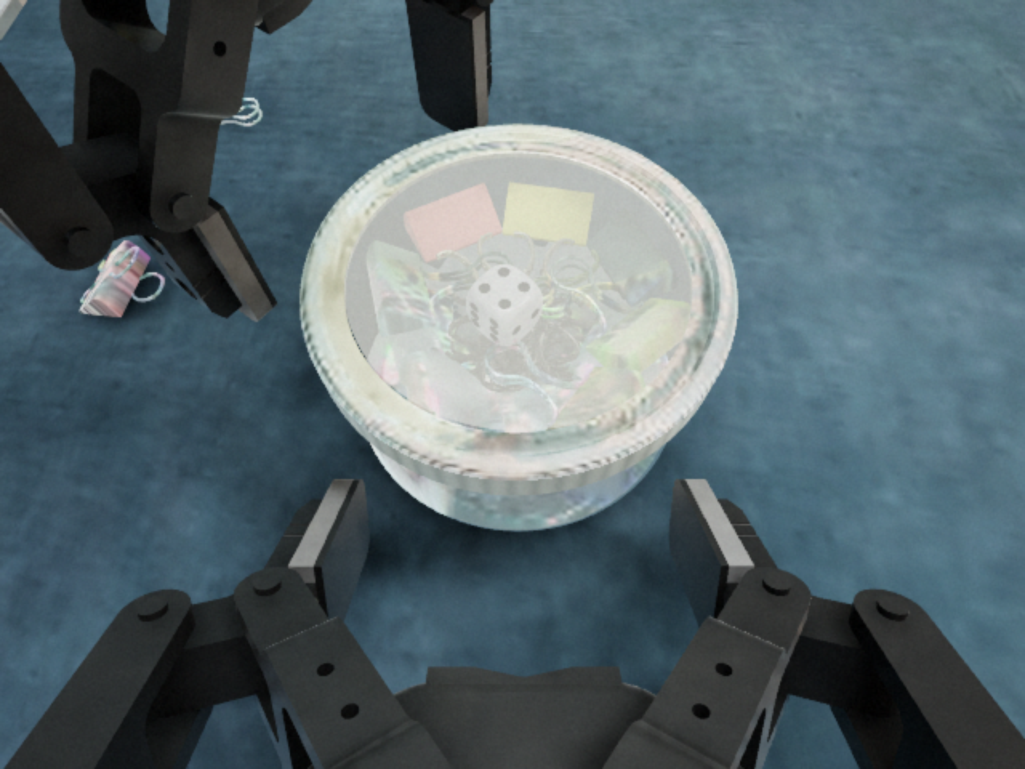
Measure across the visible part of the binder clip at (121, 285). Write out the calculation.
Actual size ≈ 2.7 cm
Edges: (91, 313), (150, 259)
Size in the image = sqrt((150 - 91)^2 + (313 - 259)^2) = 80 px
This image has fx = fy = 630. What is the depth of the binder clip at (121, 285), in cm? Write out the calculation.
Distance = focal length * actual size / size in the image = 630 * 2.7 / 80 = 21.3 cm
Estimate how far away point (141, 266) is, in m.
0.22
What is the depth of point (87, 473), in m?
0.19
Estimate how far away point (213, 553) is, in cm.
17.6
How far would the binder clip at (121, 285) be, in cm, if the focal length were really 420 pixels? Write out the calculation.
Distance = focal length * actual size / size in the image = 420 * 2.7 / 80 = 14.2 cm
